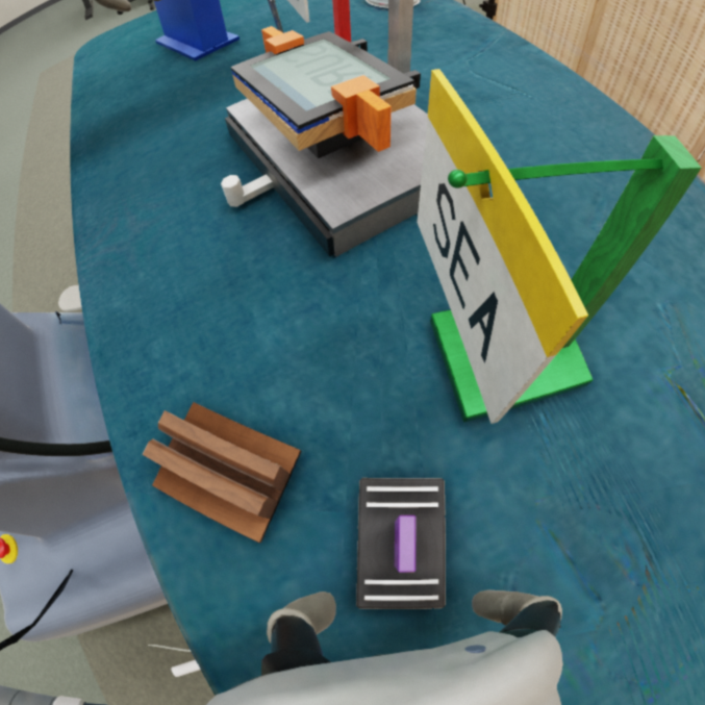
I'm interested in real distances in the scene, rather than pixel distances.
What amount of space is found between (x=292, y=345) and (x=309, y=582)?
0.173 metres

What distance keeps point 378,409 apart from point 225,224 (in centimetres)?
22.6

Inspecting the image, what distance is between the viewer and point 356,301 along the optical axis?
0.349 m

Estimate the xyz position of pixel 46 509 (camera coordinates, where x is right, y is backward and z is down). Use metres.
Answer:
(-0.466, -0.535, 0.243)

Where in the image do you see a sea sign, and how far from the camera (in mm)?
(515,296), 150 mm

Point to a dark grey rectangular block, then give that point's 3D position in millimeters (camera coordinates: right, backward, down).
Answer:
[398,581], at (26, -239, 136)

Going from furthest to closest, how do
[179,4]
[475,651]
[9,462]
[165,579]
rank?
1. [179,4]
2. [9,462]
3. [165,579]
4. [475,651]

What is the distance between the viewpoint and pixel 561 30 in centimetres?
99.1

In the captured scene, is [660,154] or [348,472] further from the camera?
[348,472]

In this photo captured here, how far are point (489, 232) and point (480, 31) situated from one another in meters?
0.624

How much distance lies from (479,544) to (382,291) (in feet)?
0.673

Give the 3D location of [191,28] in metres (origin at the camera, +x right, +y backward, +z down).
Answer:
(-0.254, -0.517, -0.487)

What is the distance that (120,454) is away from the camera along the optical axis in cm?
30.5

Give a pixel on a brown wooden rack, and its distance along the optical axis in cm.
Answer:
[228,470], 28.9 cm

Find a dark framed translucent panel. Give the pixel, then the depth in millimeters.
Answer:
[303,94], 307 millimeters

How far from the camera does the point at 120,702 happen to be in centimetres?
77.4

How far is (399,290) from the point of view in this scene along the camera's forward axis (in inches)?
13.85

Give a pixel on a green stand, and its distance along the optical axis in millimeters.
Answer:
[662,158], 148 millimeters

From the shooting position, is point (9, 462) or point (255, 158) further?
point (9, 462)

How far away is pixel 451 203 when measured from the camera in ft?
0.635

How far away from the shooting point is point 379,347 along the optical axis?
13.05 inches

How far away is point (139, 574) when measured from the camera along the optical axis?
607 millimetres
